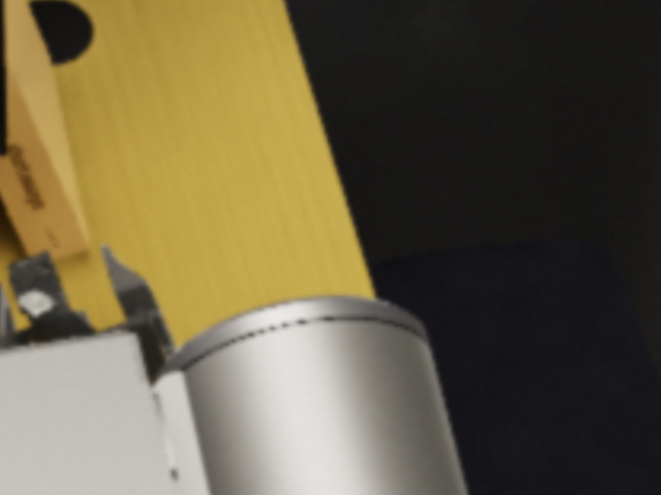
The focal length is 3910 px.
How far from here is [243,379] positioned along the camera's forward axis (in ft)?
5.25

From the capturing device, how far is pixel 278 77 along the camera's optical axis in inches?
100.84

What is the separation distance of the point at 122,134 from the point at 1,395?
3.111 ft

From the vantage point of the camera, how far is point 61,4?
259.2 centimetres

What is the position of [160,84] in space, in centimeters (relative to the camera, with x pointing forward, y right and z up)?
(255.4, -11.1, 10.7)

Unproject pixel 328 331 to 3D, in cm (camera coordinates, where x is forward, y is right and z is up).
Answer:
(160.7, -0.1, -3.5)

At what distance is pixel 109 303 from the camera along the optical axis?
96.09 inches

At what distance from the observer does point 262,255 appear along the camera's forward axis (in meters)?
2.47

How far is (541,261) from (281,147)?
92.2cm

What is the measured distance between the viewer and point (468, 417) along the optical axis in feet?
10.86

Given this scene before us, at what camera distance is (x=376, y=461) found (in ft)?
5.19

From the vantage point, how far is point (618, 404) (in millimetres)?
3326

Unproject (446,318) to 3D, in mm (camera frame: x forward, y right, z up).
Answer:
(3375, 100, -62)

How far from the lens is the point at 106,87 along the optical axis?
2550mm
